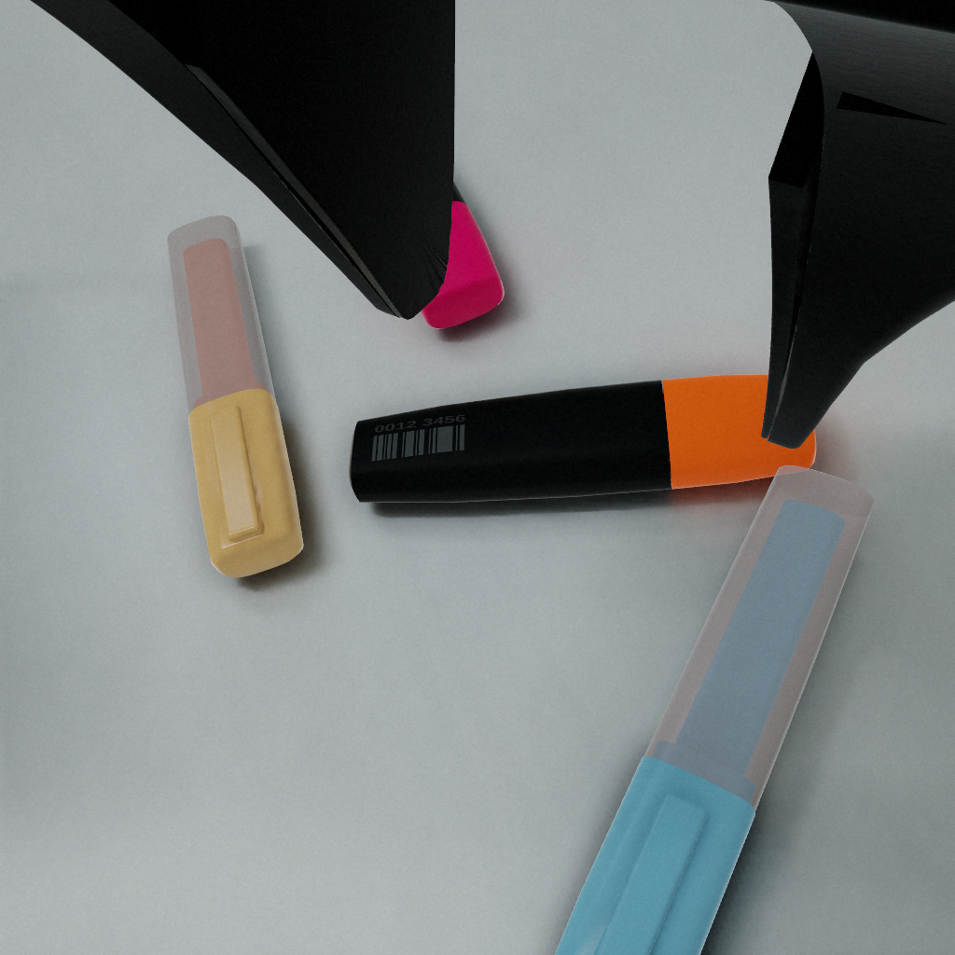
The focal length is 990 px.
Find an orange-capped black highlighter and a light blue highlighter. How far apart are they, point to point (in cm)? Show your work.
Orange-capped black highlighter: at (577, 421), depth ~ 22.2 cm
Light blue highlighter: at (781, 561), depth ~ 19.7 cm
Difference across the image ~ 4.8 cm
Depth difference = 22.2 - 19.7 = 2.5 cm
Distance = sqrt(difference across the image**2 + depth difference**2) = sqrt(4.8**2 + 2.5**2) = 5.4 cm
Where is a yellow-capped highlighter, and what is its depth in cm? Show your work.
Position in the image: (200, 253)
Edge pixels: (176, 318), (256, 306)
Span in the image = sqrt((256 - 176)**2 + (318 - 306)**2) = 81 px
True span ~ 2.1 cm
Depth = focal length * true span / span in the image = 990 * 2.1 / 81 = 25.7 cm
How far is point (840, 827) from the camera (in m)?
0.183
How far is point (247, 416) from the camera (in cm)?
24.2
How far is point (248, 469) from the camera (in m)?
0.231
